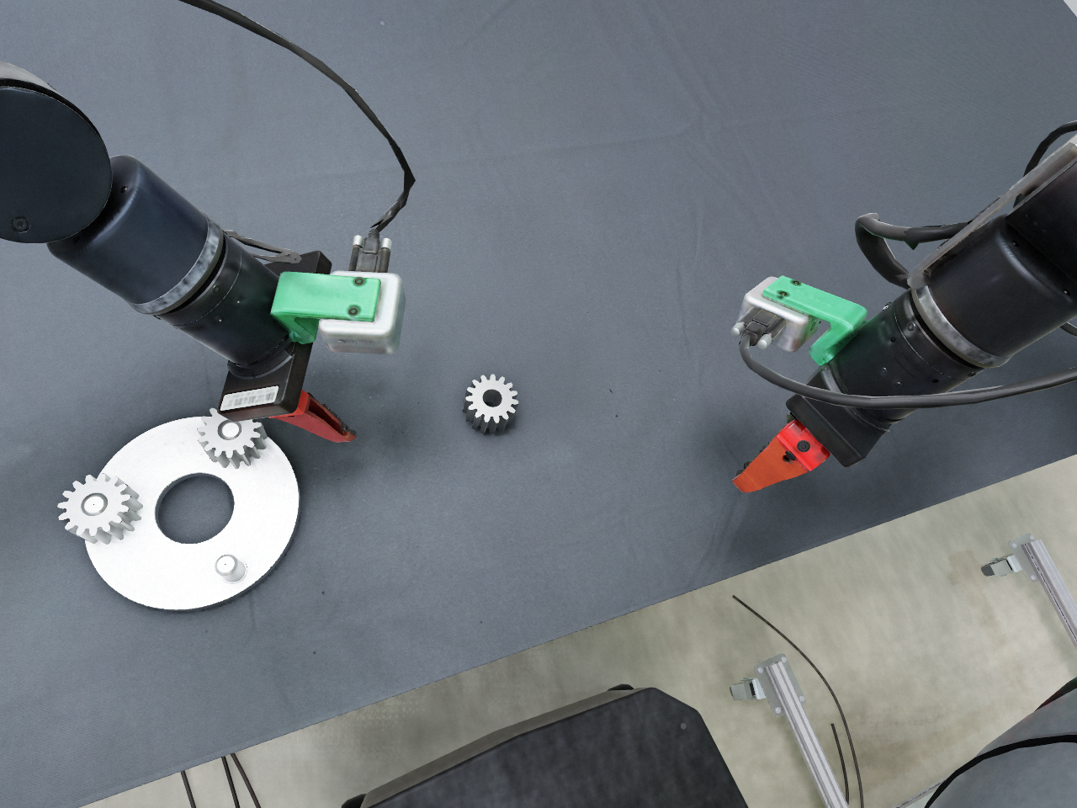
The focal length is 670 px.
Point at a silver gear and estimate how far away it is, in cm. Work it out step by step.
Position in the image: (480, 392)
Edge pixels: (481, 433), (497, 381)
Apparent size = sqrt((497 - 481)^2 + (433 - 381)^2) = 54 px
Physical size ≈ 4.3 cm
Distance from the camera = focal length * physical size / apparent size = 670 * 4.3 / 54 = 53.4 cm
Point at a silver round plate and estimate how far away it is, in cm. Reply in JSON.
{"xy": [246, 544], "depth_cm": 46.7}
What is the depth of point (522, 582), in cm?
50.2
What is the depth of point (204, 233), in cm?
33.7
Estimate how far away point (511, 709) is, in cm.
129.3
